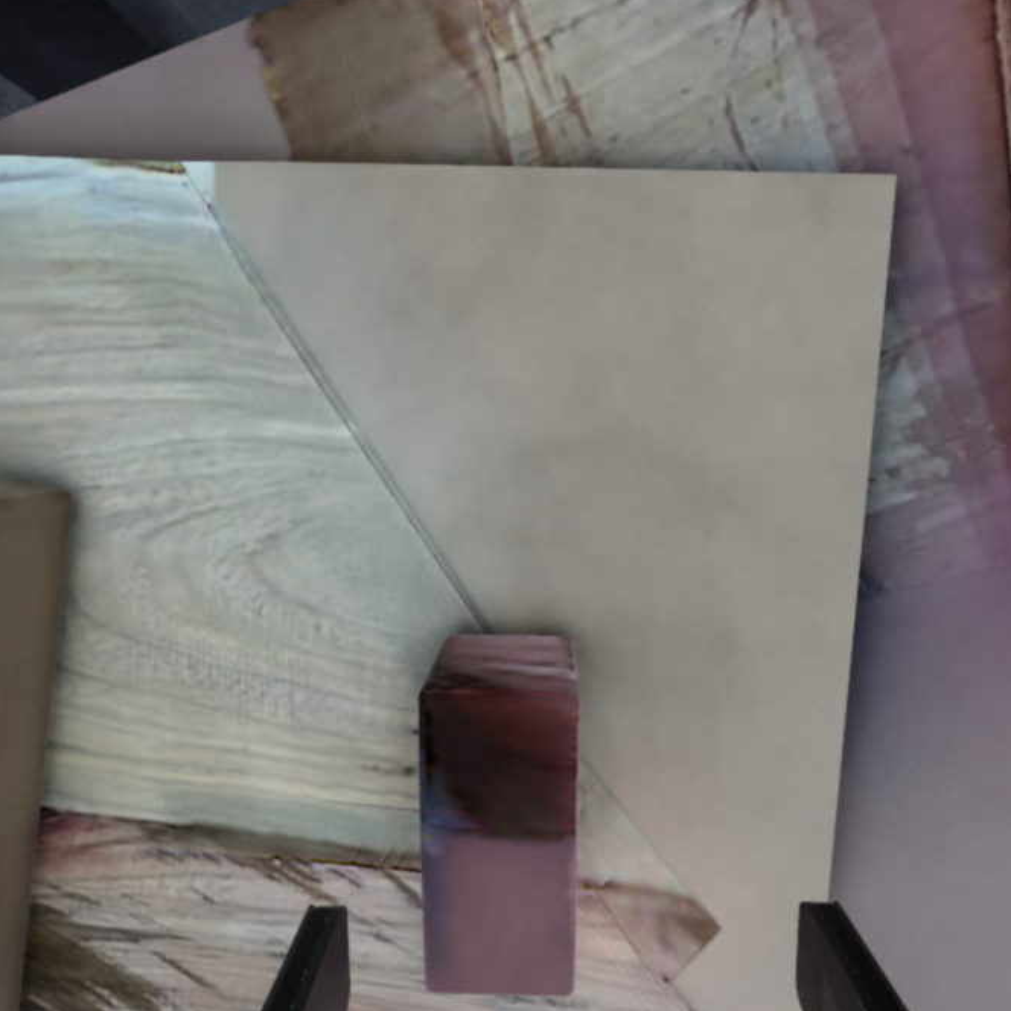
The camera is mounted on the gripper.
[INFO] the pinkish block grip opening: 45 mm
